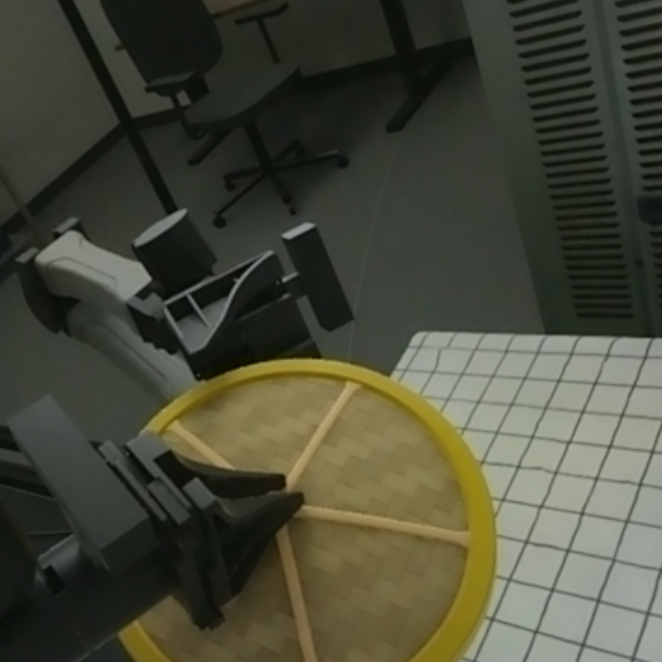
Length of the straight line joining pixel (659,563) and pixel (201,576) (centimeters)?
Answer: 50.5 cm
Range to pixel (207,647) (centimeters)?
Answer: 47.1 cm
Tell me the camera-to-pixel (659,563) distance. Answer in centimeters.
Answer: 78.6 cm
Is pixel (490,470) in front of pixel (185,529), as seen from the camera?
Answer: no
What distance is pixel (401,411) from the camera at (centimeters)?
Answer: 56.8 cm
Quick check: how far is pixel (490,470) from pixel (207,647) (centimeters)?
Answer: 52.3 cm
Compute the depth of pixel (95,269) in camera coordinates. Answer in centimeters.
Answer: 84.5 cm
